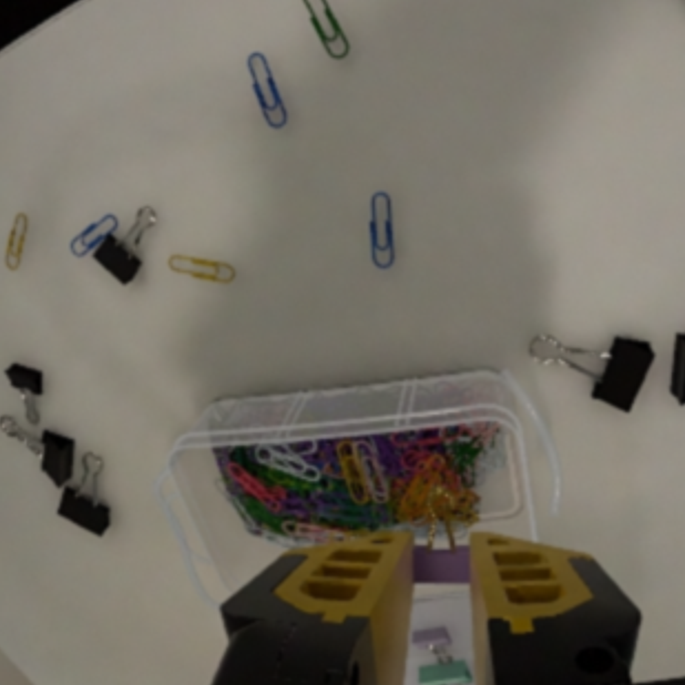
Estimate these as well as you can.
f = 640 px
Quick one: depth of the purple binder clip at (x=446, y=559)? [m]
The purple binder clip at (x=446, y=559) sits 0.156m from the camera.
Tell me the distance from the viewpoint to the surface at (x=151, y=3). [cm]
The camera sees the surface at (x=151, y=3) at a depth of 22.0cm.
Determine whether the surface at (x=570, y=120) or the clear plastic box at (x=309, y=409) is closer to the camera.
For the surface at (x=570, y=120) versus the clear plastic box at (x=309, y=409), closer to the camera is the surface at (x=570, y=120).
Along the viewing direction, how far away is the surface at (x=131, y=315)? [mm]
The distance from the camera to the surface at (x=131, y=315) is 281mm.
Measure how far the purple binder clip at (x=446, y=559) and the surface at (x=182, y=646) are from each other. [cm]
Taking depth into account, the purple binder clip at (x=446, y=559) and the surface at (x=182, y=646) are 30.4cm apart.
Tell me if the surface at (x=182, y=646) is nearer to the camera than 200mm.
No
